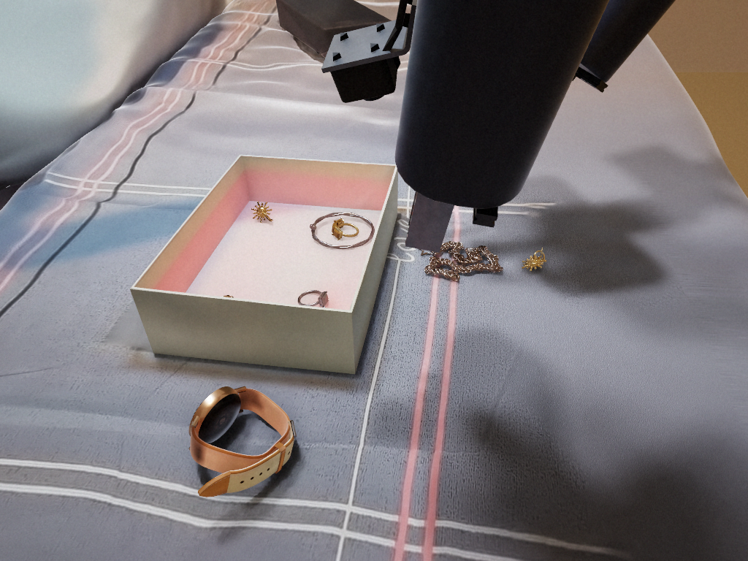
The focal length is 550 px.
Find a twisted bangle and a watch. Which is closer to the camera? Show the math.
Twisted bangle: at (334, 214), depth ≈ 51.3 cm
Watch: at (204, 421), depth ≈ 31.7 cm
Depths: 31.7 < 51.3
Answer: watch
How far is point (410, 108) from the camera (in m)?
0.163
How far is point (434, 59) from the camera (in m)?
0.145
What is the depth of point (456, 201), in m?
0.176
